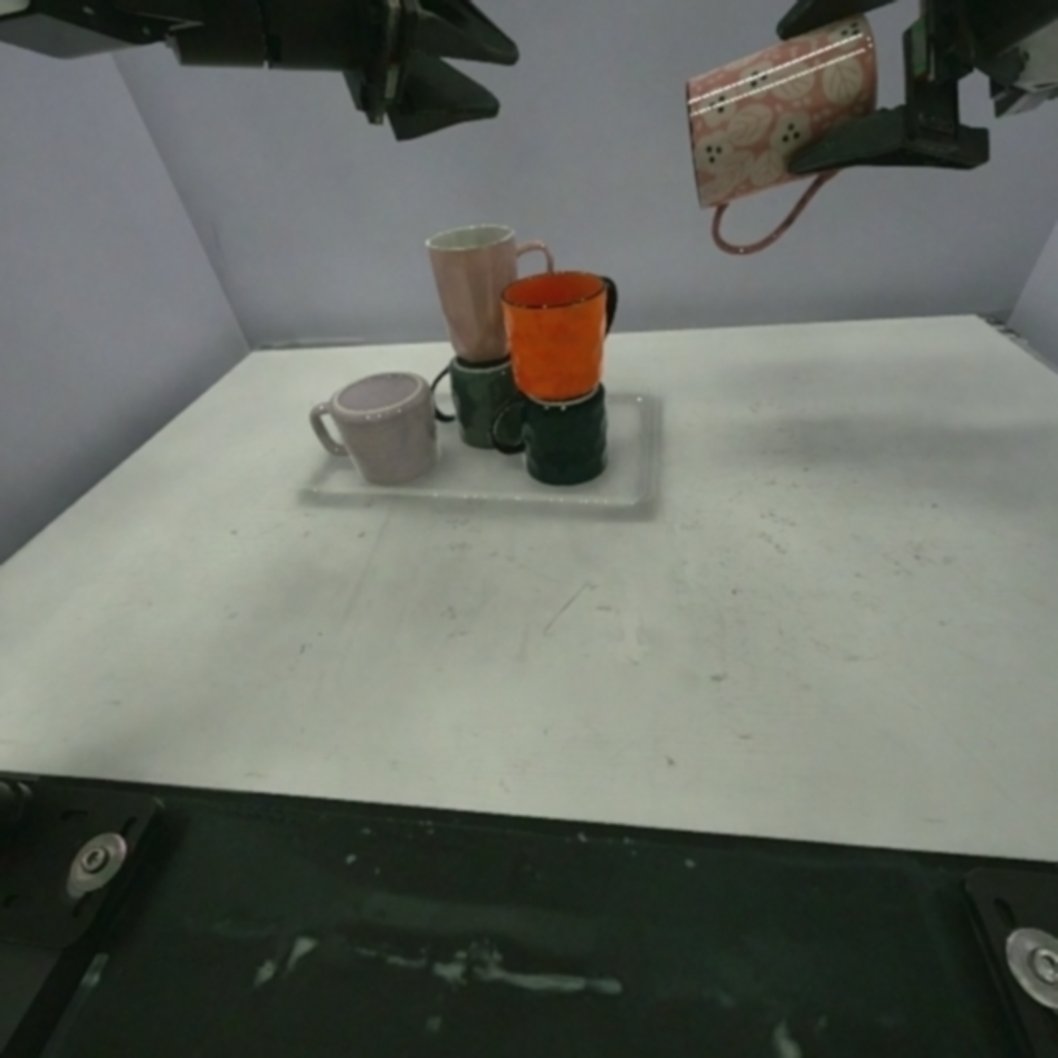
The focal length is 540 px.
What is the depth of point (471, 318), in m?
0.522
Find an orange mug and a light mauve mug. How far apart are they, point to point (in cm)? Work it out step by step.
Orange mug: at (571, 344), depth ~ 45.0 cm
Light mauve mug: at (389, 409), depth ~ 51.3 cm
Gap in the image plane ~ 17.4 cm
Depth gap = 51.3 - 45.0 = 6.3 cm
Straight-line distance = sqrt(gap in the image plane**2 + depth gap**2) = sqrt(17.4**2 + 6.3**2) = 18.5 cm
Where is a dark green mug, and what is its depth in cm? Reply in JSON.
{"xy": [551, 440], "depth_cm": 50.6}
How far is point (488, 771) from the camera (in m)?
0.332
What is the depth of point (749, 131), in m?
0.380
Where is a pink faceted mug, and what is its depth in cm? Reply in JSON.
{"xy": [476, 329], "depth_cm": 52.9}
